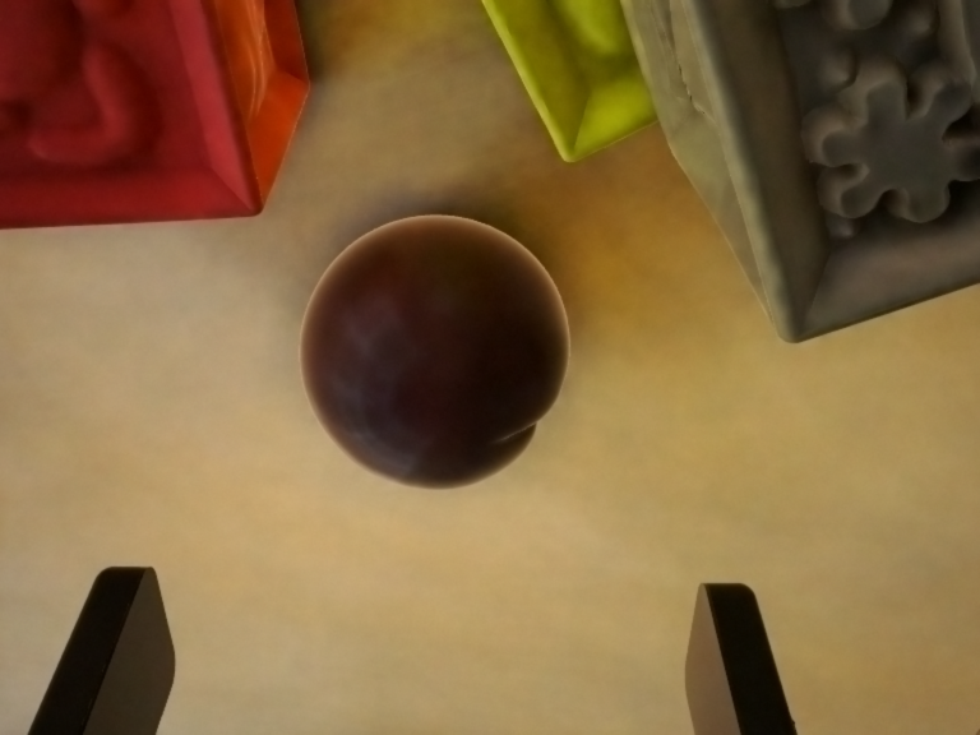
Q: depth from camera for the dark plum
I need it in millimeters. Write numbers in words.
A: One hundred seventy-four millimetres
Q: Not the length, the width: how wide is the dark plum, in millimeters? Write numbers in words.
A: Forty-eight millimetres
